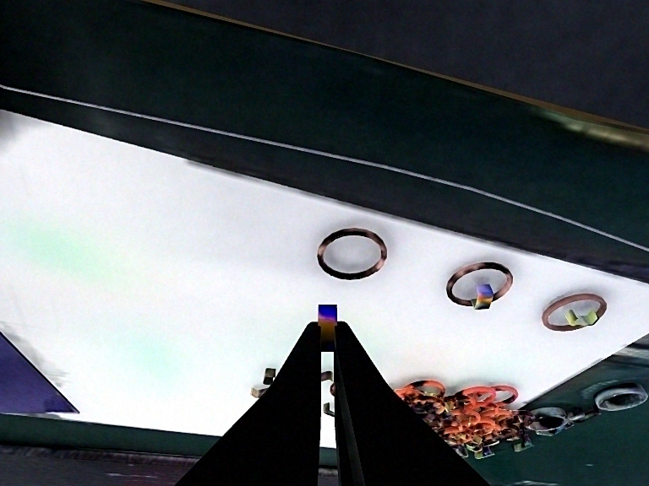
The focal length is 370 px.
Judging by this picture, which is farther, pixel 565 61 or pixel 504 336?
pixel 565 61

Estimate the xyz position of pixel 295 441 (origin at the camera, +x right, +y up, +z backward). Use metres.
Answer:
(-0.004, -0.026, -0.048)

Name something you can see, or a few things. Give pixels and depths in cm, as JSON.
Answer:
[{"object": "pale grey ring", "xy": [558, 415], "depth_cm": 21.7}, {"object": "reddish-brown ring", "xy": [568, 299], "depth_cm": 14.3}]

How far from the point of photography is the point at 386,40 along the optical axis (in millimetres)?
845

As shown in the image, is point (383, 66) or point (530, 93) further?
point (530, 93)

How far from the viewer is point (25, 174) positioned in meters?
0.105

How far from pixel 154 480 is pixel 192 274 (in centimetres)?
25.6

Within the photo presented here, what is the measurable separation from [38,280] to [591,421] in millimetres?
314

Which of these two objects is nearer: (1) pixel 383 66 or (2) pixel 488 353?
(1) pixel 383 66

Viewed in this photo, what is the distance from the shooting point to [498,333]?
0.165 meters

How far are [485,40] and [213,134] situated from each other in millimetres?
955

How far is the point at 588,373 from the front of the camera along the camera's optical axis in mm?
193

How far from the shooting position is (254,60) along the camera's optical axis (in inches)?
3.36

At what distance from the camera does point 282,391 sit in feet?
0.199

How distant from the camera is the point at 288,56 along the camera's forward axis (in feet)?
0.279

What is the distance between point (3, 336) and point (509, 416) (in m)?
0.262

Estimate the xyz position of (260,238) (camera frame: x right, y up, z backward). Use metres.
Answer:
(-0.021, 0.002, -0.123)

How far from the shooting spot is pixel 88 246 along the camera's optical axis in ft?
0.411
